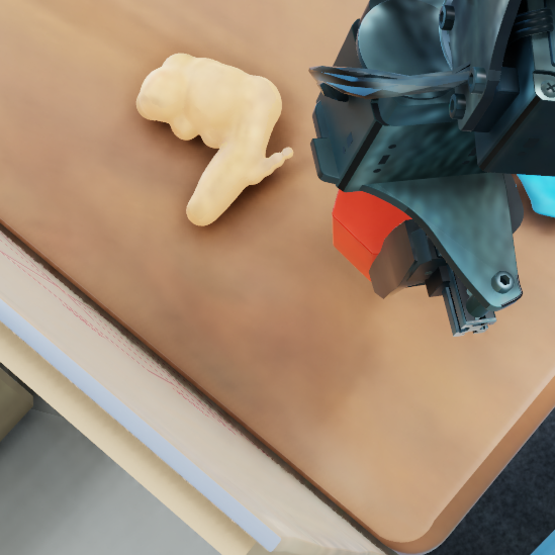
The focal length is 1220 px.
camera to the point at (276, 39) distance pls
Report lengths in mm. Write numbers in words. Four hundred forty-six millimetres
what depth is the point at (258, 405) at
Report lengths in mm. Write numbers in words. Four hundred three millimetres
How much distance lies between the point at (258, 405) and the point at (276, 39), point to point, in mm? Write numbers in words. One hundred thirty-six millimetres
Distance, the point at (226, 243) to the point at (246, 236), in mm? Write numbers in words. Seven millimetres
